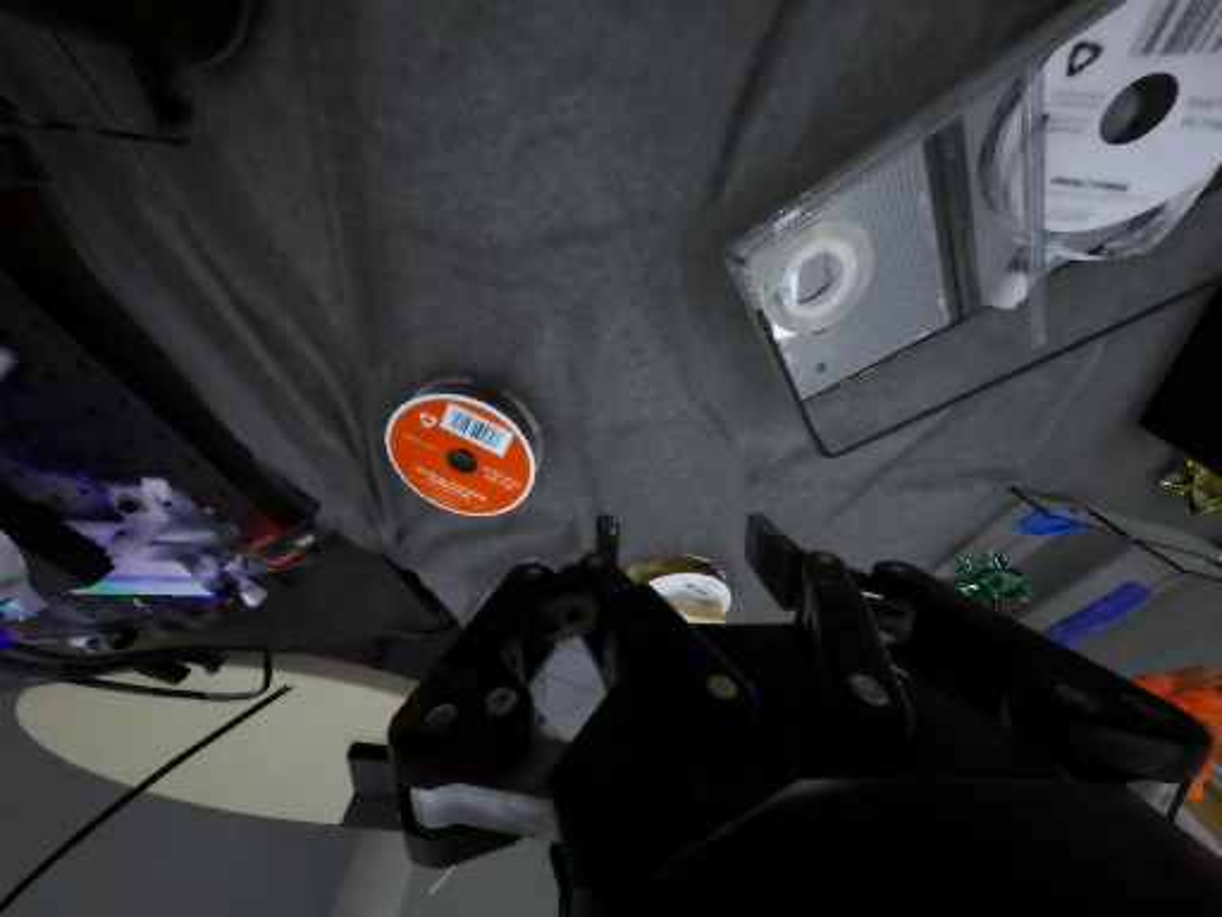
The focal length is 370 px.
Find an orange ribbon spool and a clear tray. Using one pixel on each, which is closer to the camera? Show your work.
Orange ribbon spool: pixel (426, 454), depth ≈ 24.6 cm
Clear tray: pixel (979, 244), depth ≈ 18.2 cm
Depths: 18.2 < 24.6
Closer to the camera: clear tray
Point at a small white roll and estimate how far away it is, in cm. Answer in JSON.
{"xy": [846, 278], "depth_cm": 18.7}
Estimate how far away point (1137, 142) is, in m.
0.148
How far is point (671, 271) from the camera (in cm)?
20.6
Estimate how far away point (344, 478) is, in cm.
26.7
